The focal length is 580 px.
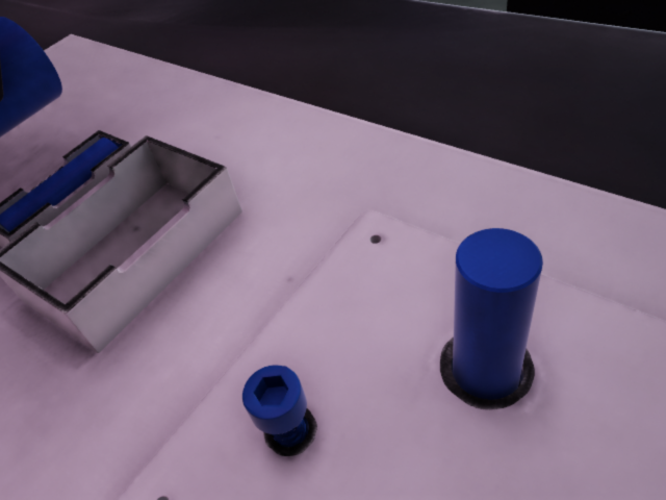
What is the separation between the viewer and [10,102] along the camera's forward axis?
0.199m

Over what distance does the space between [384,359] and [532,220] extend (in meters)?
0.071

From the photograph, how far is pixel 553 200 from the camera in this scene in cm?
18.5

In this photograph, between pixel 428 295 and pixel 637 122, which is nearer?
pixel 428 295

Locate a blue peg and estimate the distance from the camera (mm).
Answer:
(480, 348), 120 mm

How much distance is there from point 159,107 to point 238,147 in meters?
0.053

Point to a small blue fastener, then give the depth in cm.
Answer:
(273, 395), 12.6 cm

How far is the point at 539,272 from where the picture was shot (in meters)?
0.106

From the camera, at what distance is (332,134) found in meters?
0.224

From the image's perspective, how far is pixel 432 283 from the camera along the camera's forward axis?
0.159 m

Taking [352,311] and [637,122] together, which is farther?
[637,122]

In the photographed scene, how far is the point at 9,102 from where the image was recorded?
19.9 centimetres

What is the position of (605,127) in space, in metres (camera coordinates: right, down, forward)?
(0.101, -0.045, 0.214)

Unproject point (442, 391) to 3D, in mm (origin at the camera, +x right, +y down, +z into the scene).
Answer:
(26, 34, 137)

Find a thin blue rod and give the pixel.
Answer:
[72,172]

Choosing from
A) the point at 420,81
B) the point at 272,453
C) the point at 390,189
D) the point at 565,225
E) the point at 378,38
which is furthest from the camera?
the point at 378,38

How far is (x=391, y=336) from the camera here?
0.149 m

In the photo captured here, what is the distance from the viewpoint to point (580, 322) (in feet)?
0.473

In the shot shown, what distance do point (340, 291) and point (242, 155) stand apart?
86mm

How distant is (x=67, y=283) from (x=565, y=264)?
15.7cm
